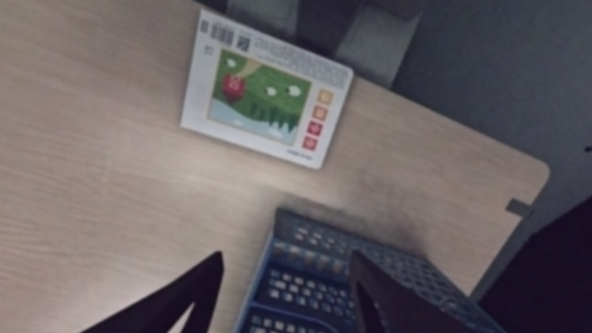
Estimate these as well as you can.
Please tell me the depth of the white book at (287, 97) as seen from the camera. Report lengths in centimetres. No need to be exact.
It's 25 centimetres away.
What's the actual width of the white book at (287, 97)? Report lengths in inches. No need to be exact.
Probably around 5 inches.
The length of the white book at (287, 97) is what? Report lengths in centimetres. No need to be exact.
I'd put the white book at (287, 97) at 18 centimetres.
